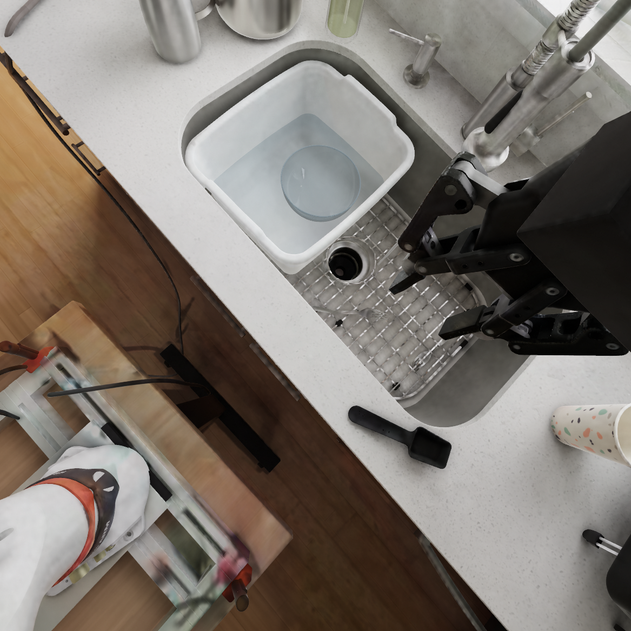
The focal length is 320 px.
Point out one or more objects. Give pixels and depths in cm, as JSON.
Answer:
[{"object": "metal sink grid", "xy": [463, 344], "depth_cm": 74.5}, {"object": "metal pitcher", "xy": [165, 34], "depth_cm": 50.0}, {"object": "paper cup", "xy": [630, 446], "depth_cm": 45.5}, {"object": "kitchen tap", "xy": [496, 138], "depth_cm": 34.7}, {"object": "container", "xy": [335, 170], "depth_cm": 70.4}, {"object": "black utensil", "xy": [430, 444], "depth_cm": 47.5}]

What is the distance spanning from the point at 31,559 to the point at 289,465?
109.4cm

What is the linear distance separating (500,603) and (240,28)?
39.53 inches

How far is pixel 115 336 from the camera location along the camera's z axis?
4.274ft

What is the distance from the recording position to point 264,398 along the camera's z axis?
52.51 inches

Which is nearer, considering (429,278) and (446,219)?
(446,219)

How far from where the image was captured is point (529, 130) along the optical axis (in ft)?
1.716

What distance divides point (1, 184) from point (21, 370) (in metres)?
1.337

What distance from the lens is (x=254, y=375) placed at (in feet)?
4.416

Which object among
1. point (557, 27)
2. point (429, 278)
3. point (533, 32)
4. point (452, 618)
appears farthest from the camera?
point (452, 618)

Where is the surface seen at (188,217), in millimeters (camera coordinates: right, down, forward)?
(-205, -157, 499)

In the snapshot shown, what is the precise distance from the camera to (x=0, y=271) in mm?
1291

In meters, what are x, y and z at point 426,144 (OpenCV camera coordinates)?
(0.220, -0.340, 0.625)

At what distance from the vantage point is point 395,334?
732 mm

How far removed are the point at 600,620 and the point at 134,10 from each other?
4.069ft

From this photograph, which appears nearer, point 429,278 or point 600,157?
point 600,157

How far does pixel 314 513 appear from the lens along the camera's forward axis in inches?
50.23

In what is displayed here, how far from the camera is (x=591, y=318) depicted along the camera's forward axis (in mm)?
176
